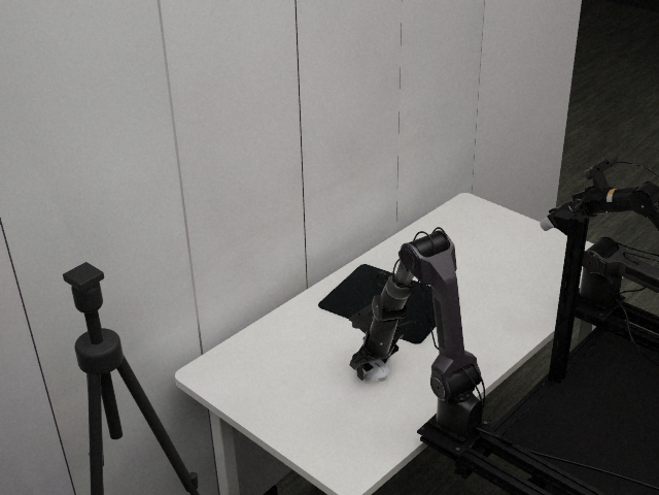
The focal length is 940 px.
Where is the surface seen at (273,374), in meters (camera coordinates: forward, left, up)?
(2.284, 0.137, -0.310)

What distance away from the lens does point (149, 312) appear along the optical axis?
222.1 cm

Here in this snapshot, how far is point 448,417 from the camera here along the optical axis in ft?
6.545

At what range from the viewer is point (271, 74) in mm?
2225

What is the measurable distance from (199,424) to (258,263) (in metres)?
0.461

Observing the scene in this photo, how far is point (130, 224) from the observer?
2077 millimetres

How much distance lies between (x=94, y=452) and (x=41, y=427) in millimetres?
489

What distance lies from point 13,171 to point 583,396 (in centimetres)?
134.5

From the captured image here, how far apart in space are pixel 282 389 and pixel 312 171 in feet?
1.950

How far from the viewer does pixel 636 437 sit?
205.3 centimetres

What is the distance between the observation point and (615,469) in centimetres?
197.7

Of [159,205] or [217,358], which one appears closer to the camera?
[159,205]

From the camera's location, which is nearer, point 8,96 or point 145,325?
point 8,96

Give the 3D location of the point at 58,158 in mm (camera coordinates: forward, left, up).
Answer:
(1897, 550, 180)

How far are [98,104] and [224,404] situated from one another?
0.757 m

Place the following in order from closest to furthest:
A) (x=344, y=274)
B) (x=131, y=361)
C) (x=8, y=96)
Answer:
(x=8, y=96) < (x=131, y=361) < (x=344, y=274)

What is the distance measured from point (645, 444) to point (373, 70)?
3.852 ft

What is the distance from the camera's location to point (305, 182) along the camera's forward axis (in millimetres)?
2473

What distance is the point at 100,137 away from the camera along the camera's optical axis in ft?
6.356

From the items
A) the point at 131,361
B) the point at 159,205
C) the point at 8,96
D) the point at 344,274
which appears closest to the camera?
the point at 8,96

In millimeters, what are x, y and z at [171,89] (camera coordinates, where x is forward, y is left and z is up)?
(1995, 337, 337)

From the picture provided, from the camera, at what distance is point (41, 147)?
1865 mm

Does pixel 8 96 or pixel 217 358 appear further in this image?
pixel 217 358
